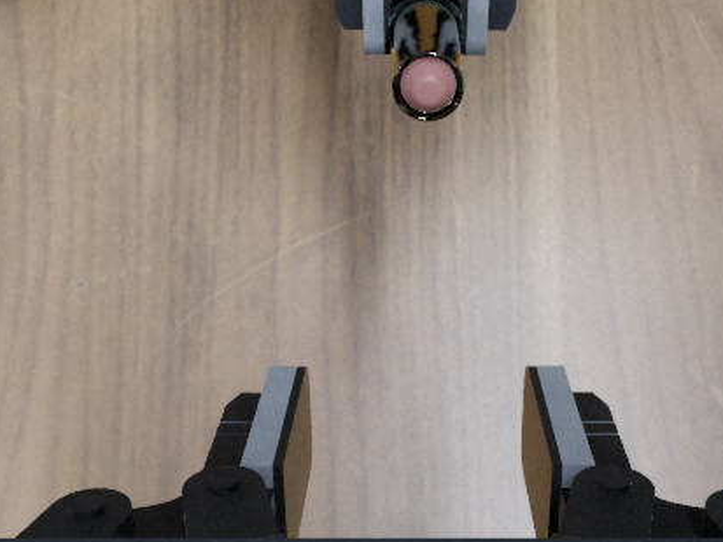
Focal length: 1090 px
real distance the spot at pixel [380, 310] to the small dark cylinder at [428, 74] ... 6 in
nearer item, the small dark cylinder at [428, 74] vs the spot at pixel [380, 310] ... The small dark cylinder at [428, 74]
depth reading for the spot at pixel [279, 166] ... 15 in
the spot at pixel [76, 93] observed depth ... 16 in
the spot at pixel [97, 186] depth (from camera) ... 15 in
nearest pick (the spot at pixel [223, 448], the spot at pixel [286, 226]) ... The spot at pixel [223, 448]
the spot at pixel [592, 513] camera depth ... 6 in
